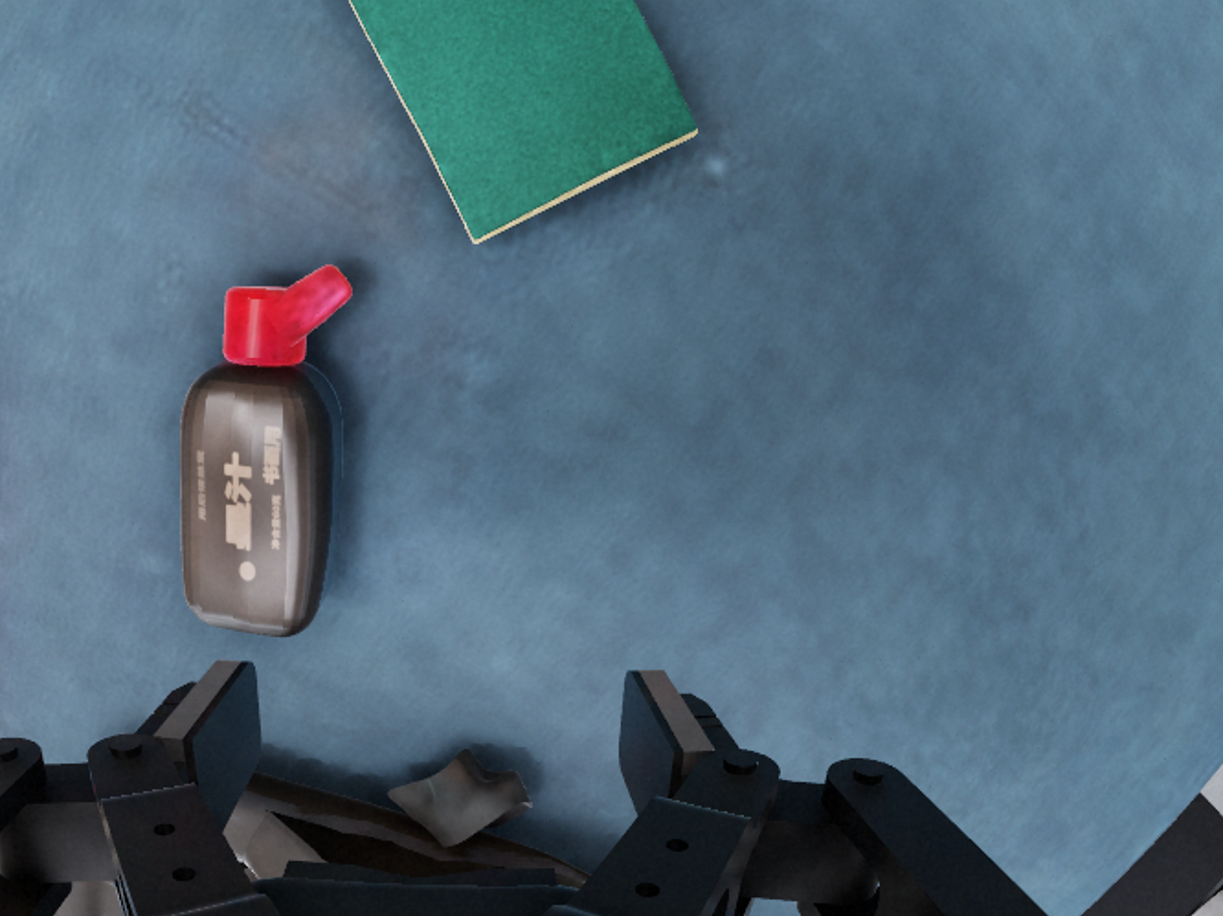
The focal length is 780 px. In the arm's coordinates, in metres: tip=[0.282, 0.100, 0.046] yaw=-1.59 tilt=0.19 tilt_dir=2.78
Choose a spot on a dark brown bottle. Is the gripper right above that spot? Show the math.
Dark brown bottle: pixel (259, 557)
Going straight down, the gripper lands at: (473, 517)
Error right in the picture ≈ -0.061 m
Error up in the picture ≈ -0.003 m
Picture right, in the arm's axes = (cos(yaw), sin(yaw)) = (cos(-1.59), sin(-1.59)) = (-0.019, -1.000)
Picture up, in the arm's axes = (-sin(yaw), cos(yaw)) = (1.000, -0.019)
Move = error right × picture right + error up × picture up = -0.061 × (-0.019, -1.000) + (-0.003) × (1.000, -0.019) = (-0.002, 0.061) m
Goal = tip + move = (0.282, 0.100) + (-0.002, 0.061) = (0.280, 0.161) m
Distance to move = √((-0.002)² + 0.061²) = 0.061 m
Lined up (within 0.02 m)? 0.061 ≥ 0.02, so no
